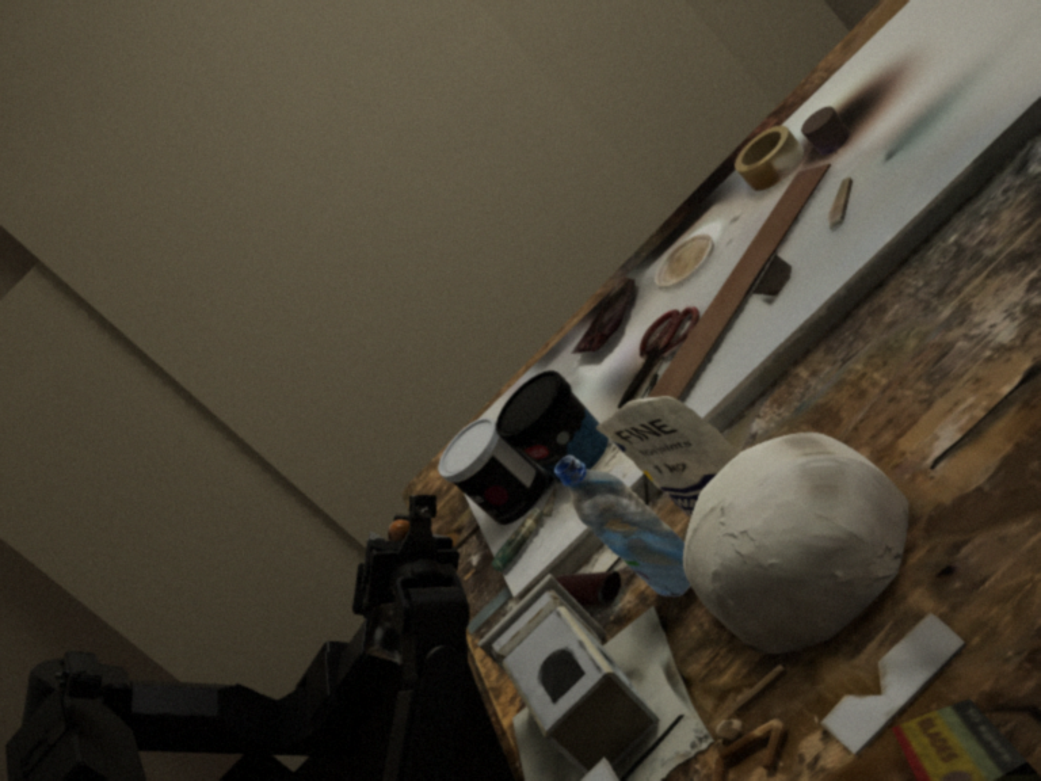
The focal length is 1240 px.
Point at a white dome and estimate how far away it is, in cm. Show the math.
Location: (752, 551)
Edge pixels: (715, 616), (869, 462)
Span in the image = sqrt((869 - 715)^2 + (616 - 462)^2) = 218 px
Physical span ≈ 23.2 cm
Distance from the camera = focal length * physical span / span in the image = 1240 * 23.2 / 218 = 132.0 cm
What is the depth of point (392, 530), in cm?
149.4
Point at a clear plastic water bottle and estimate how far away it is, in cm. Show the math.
Location: (602, 505)
Edge pixels: (605, 543), (645, 503)
Span in the image = sqrt((645 - 605)^2 + (543 - 503)^2) = 57 px
Physical span ≈ 6.6 cm
Distance from the camera = focal length * physical span / span in the image = 1240 * 6.6 / 57 = 143.6 cm
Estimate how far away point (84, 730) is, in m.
1.533
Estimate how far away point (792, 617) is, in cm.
128.6
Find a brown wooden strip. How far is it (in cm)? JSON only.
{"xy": [754, 269], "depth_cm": 184.1}
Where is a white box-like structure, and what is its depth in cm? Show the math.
Location: (544, 670)
Edge pixels: (516, 604), (626, 754)
Span in the image = sqrt((626 - 516)^2 + (754 - 604)^2) = 186 px
Physical span ≈ 22.9 cm
Distance from the camera = focal length * physical span / span in the image = 1240 * 22.9 / 186 = 152.7 cm
